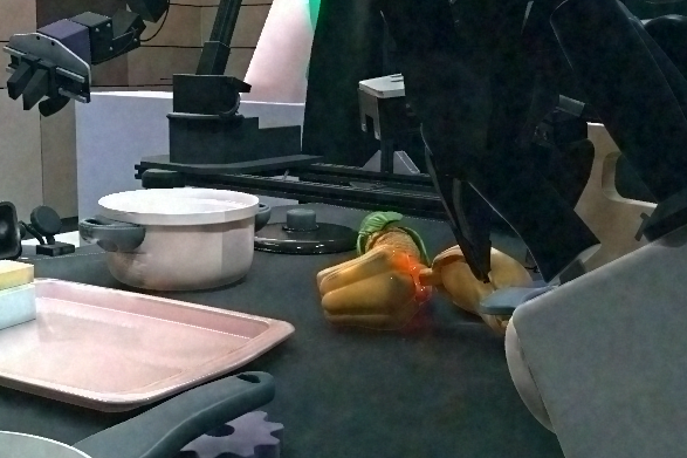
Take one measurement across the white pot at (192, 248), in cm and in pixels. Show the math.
Physical span ≈ 11.9 cm
Edges: (83, 239), (253, 239)
Span in the image = 253 − 83 = 170 px
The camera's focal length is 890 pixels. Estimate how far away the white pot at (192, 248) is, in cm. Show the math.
Depth = focal length × physical span ÷ span in the image = 890 × 11.9 ÷ 170 = 62.3 cm
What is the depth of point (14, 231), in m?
0.696
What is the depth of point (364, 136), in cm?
122.1
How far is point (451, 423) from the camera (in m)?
0.403
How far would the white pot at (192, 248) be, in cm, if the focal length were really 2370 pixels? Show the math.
Depth = focal length × physical span ÷ span in the image = 2370 × 11.9 ÷ 170 = 165.9 cm
